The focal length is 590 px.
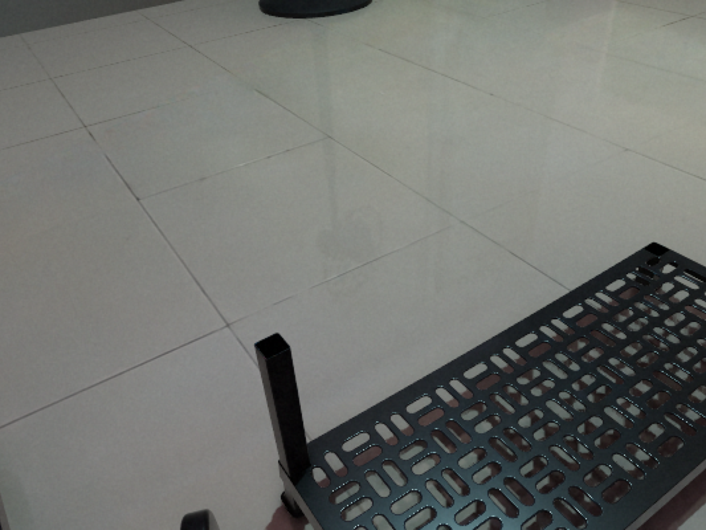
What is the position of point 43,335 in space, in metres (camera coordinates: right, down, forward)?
(-0.407, 0.093, 0.765)

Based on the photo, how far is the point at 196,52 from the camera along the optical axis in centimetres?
168.7

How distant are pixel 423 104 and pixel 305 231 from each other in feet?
1.741

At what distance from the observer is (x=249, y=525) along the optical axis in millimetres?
545

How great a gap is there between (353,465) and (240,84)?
1.165 meters

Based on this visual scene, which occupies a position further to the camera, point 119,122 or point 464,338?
point 119,122

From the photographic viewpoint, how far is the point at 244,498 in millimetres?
566

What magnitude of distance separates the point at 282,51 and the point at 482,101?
0.648m

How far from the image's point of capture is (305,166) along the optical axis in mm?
1099

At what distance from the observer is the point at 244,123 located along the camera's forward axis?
126.8 cm

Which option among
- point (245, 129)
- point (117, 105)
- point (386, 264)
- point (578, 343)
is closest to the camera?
point (578, 343)

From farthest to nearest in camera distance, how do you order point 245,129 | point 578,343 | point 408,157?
point 245,129, point 408,157, point 578,343

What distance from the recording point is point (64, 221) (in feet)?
3.243

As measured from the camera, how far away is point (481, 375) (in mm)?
600

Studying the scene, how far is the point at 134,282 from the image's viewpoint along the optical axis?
0.845 metres

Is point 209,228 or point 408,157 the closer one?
point 209,228

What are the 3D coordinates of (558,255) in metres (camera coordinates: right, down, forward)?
(0.292, -0.014, 0.843)

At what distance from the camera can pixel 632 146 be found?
108.9 cm

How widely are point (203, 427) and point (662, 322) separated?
0.512m

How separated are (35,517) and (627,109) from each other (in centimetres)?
122.5

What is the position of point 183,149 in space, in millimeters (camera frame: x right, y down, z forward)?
(-344, -235, 1186)

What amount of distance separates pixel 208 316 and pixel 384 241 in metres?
0.285

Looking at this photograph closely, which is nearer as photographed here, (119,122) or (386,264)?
(386,264)
